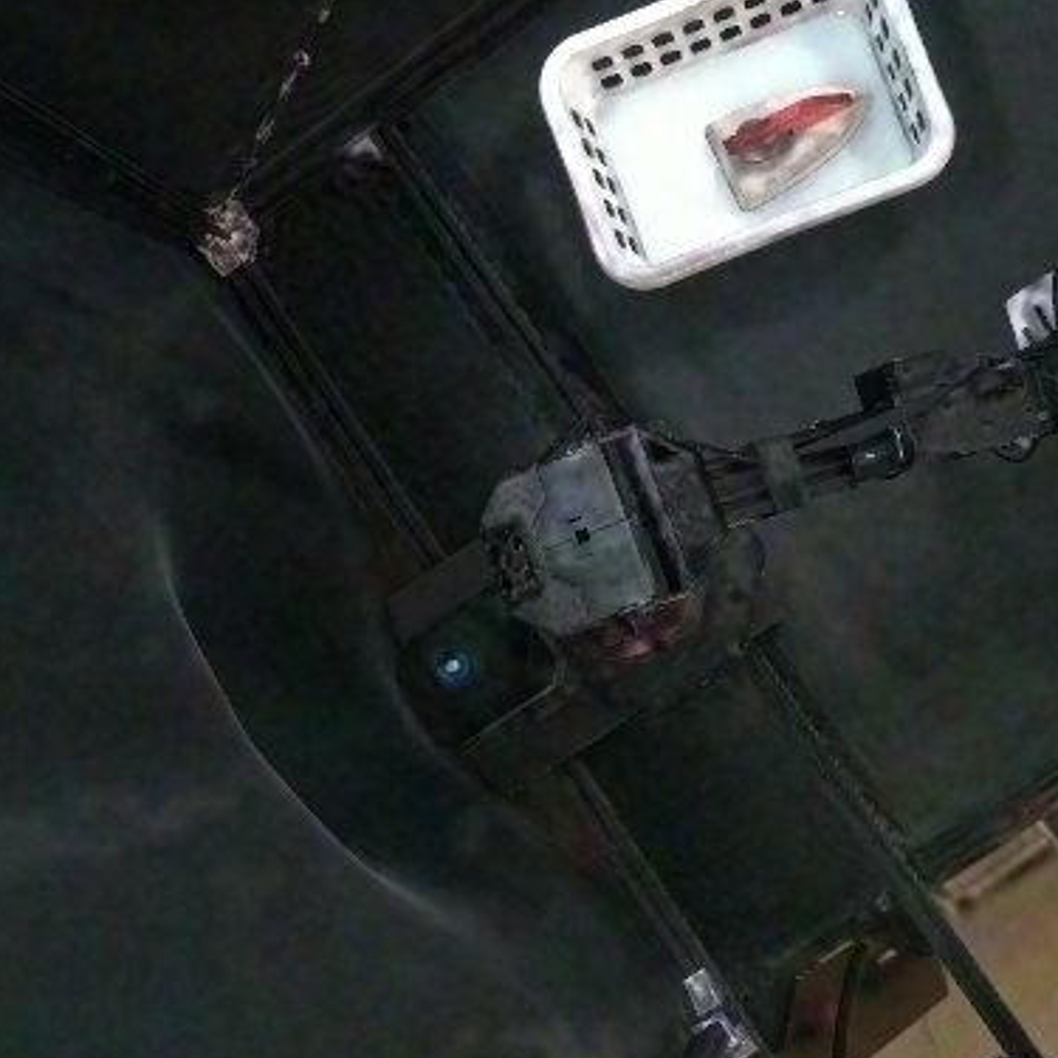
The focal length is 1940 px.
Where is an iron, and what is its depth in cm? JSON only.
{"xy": [768, 142], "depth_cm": 149.2}
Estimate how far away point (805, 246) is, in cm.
152.0
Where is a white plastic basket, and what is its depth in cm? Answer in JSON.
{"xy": [684, 241], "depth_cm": 153.6}
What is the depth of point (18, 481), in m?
0.94
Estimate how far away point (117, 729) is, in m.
0.90
